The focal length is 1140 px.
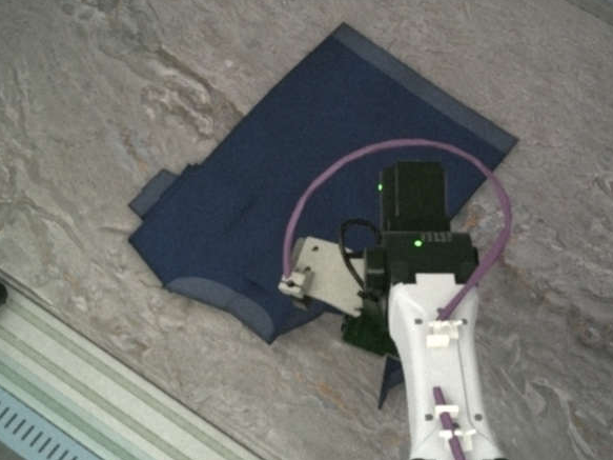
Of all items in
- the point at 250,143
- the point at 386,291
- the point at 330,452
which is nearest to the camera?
the point at 386,291

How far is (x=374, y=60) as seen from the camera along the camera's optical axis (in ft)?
4.546

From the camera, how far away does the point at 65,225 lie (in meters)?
1.283

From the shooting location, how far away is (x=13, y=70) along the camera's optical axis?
54.17 inches

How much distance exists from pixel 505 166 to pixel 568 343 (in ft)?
0.743

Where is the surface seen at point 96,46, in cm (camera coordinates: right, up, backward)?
(-25.5, 22.2, -139.3)

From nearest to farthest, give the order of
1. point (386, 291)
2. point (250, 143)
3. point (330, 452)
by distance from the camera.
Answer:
point (386, 291)
point (330, 452)
point (250, 143)

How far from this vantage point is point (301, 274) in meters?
1.003

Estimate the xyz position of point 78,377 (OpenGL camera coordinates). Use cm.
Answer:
(-23.8, -15.3, -120.5)

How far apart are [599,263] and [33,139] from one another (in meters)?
0.665

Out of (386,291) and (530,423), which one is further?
(530,423)

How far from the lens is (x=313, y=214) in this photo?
1.288m

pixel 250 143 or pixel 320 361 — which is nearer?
pixel 320 361

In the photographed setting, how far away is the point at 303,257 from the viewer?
1.034m

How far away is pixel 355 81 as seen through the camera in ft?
4.499

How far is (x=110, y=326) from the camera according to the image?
4.034 ft

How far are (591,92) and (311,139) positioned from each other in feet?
1.150

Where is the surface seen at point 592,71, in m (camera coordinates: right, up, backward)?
(0.353, 0.196, -1.391)

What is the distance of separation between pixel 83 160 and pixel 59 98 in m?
0.092

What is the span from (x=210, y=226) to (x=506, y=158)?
0.356 metres

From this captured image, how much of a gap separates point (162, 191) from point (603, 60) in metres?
0.566

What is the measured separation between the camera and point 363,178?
1.311 metres
